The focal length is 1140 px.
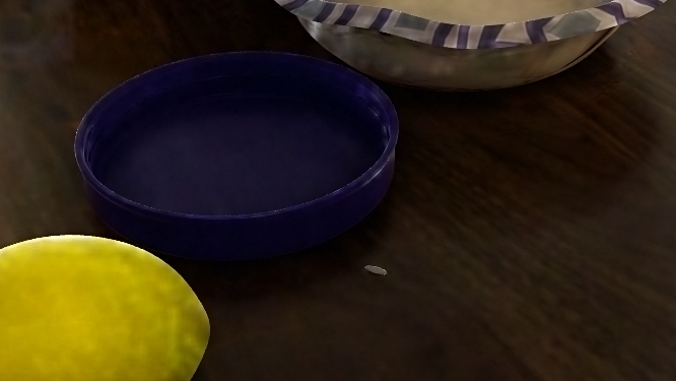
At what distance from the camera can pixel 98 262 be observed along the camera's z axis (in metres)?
0.23

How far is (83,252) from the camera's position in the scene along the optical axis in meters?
0.24

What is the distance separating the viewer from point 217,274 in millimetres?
302

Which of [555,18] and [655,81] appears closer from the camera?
[555,18]

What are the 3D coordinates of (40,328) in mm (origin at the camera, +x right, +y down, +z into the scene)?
(-60, 28, 225)

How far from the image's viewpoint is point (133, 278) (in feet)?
0.77

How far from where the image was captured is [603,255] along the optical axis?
1.002ft

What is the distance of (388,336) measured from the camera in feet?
0.92

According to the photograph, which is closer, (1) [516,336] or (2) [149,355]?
(2) [149,355]

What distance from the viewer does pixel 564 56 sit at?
367 mm

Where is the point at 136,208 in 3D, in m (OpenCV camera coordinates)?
(-0.054, 0.005, 0.301)

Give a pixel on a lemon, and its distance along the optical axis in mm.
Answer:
[81, 335], 226 mm

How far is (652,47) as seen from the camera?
402 millimetres

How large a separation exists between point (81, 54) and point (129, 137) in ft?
0.22

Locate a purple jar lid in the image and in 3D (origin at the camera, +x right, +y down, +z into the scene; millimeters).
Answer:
(283, 159), at (-16, -10, 345)

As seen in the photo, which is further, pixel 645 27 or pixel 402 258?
pixel 645 27

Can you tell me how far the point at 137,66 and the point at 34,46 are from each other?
0.04 metres

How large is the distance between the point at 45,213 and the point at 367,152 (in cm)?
9.8

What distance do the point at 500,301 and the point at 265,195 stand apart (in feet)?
0.26
